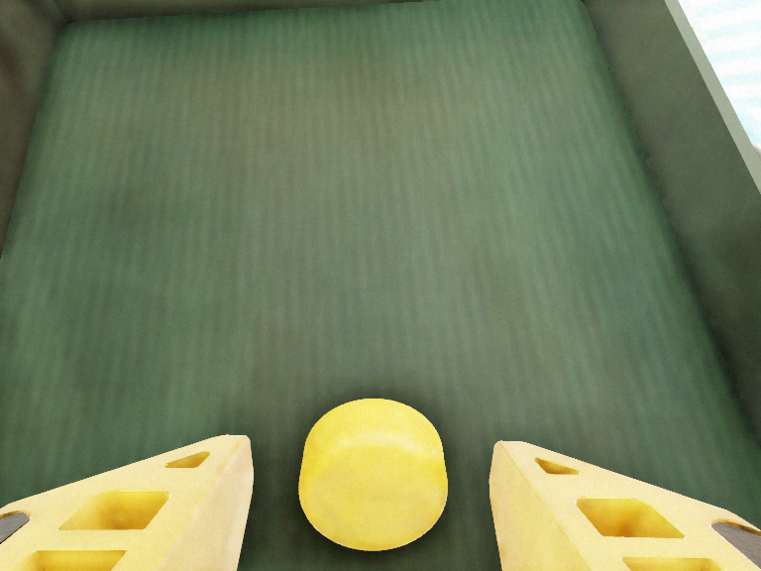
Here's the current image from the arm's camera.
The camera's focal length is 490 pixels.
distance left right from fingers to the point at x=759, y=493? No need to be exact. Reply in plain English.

In the left-right direction, the point at x=759, y=493 is displaced from the claw by 0.09 m to the right.

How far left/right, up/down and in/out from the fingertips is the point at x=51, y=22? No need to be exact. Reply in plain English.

Your fingertips get to the point at x=51, y=22 if you move the hand 0.11 m to the left, 0.08 m up and 0.13 m forward.

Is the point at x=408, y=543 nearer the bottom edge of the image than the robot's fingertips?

Yes.

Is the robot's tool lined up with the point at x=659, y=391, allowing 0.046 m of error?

No.

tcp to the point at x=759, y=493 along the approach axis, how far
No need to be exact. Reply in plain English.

The point at x=759, y=493 lies ahead of the gripper tips, along the gripper axis, by 0.01 m.

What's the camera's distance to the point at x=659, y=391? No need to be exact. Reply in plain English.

In camera coordinates, the point at x=659, y=391 has a depth of 0.13 m.

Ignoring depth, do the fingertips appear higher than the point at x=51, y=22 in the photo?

No.

